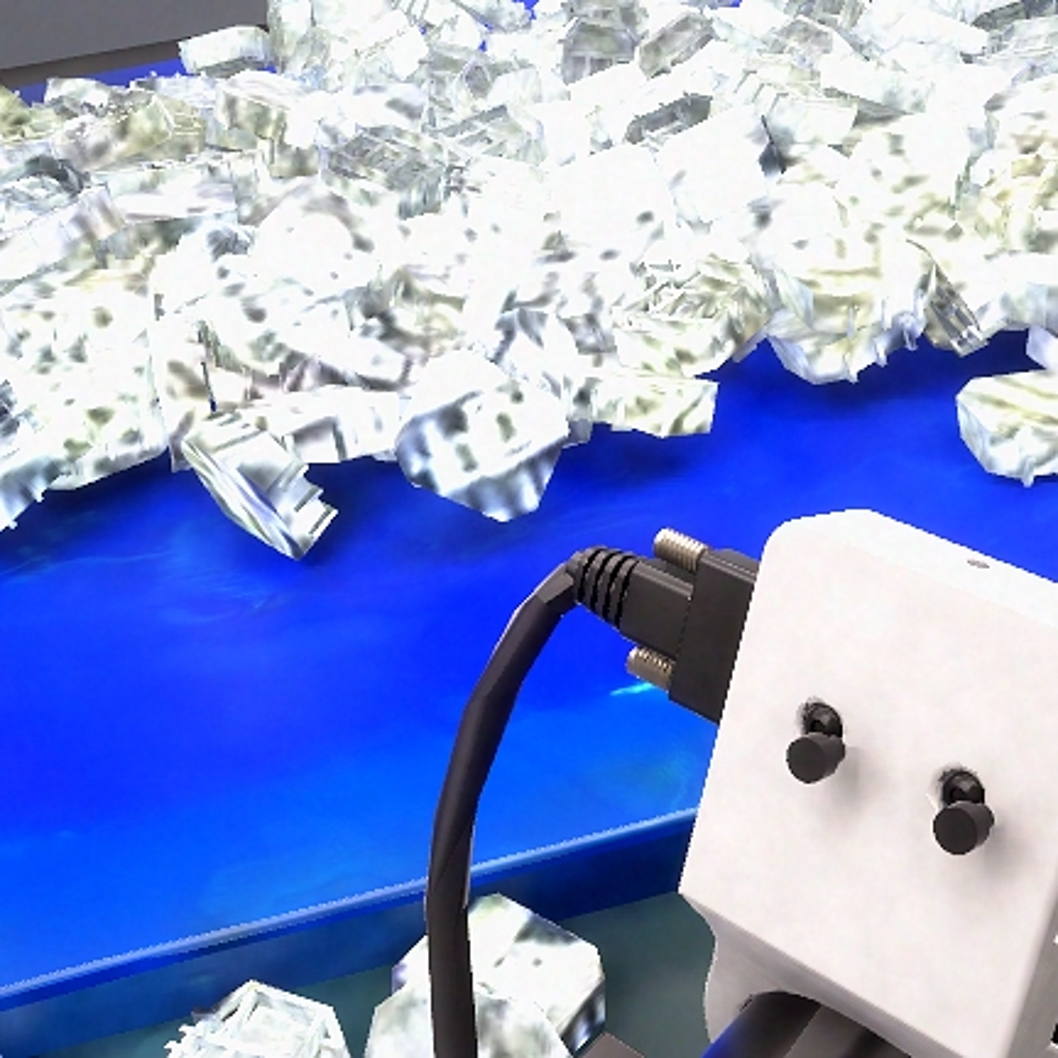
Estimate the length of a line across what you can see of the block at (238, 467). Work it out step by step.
Actual span ≈ 5.1 cm
Opposite edges: (191, 431), (320, 532)
Span in the image = sqrt((320 - 191)^2 + (532 - 431)^2) = 164 px
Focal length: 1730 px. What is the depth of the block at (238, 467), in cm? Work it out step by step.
Depth = focal length * actual span / span in the image = 1730 * 5.1 / 164 = 53.8 cm
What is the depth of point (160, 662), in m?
0.516
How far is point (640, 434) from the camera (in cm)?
60.1
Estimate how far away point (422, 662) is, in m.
0.505
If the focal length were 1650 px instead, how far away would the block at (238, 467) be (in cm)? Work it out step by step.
Depth = focal length * actual span / span in the image = 1650 * 5.1 / 164 = 51.3 cm
